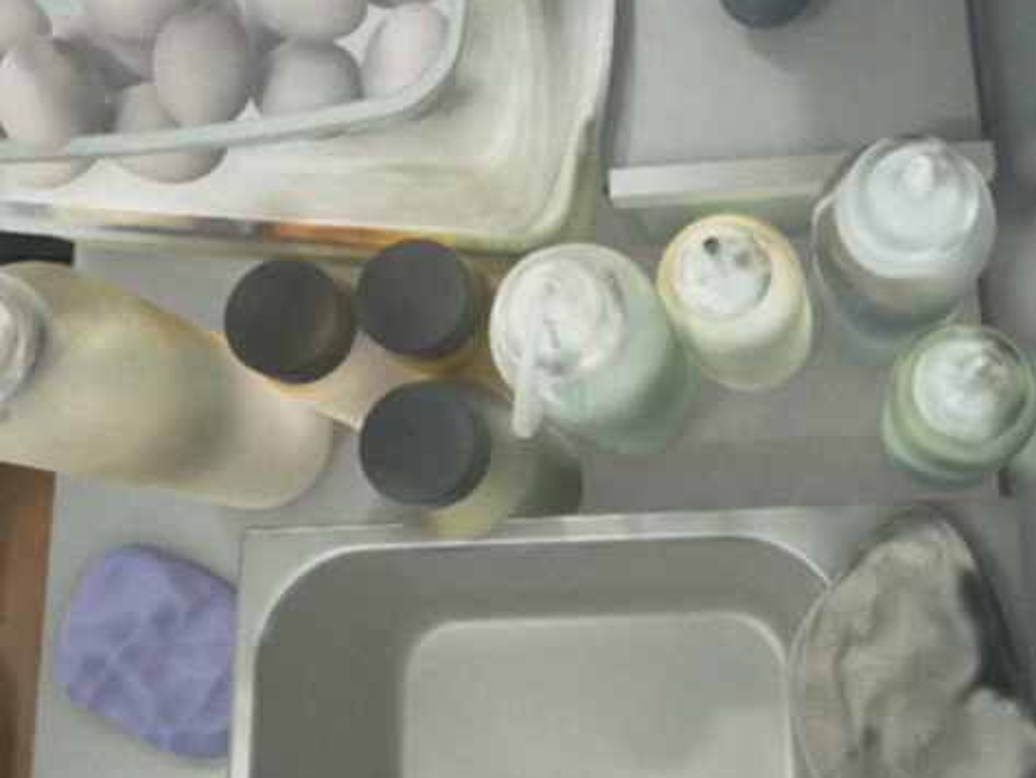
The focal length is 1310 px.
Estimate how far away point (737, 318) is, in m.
0.525
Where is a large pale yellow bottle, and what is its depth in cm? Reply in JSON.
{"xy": [130, 413], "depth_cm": 48.9}
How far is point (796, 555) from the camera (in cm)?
52.0
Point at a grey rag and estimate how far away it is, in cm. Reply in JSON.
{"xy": [918, 717], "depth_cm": 46.0}
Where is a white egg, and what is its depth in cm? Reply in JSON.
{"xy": [58, 97], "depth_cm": 53.3}
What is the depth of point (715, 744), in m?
0.598
